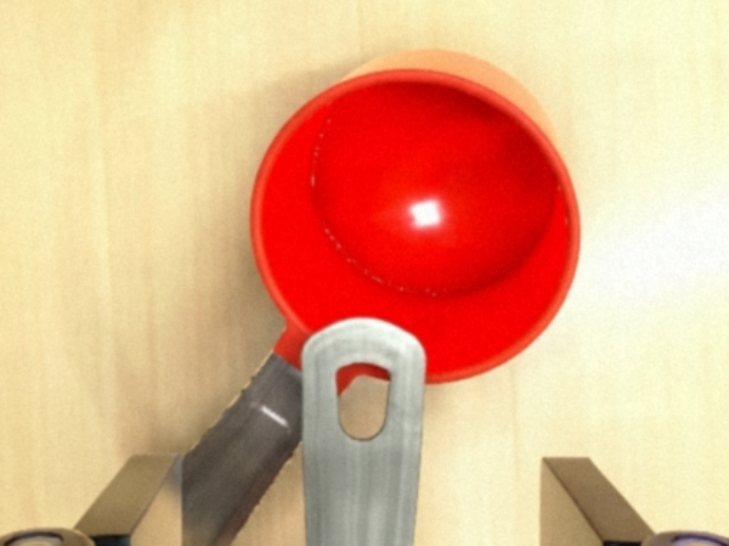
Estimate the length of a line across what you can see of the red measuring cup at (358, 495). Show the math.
True size: about 1.8 cm
Opposite edges: (303, 495), (417, 495)
Size in pixels = 417 - 303 = 114 px
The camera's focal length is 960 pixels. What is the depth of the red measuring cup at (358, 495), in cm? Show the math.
Depth = focal length * true size / size in pixels = 960 * 1.8 / 114 = 15.2 cm
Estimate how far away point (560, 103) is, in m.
0.190
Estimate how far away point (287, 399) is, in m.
0.166
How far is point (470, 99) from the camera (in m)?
0.176
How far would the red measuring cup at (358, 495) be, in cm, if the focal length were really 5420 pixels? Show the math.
Depth = focal length * true size / size in pixels = 5420 * 1.8 / 114 = 85.6 cm
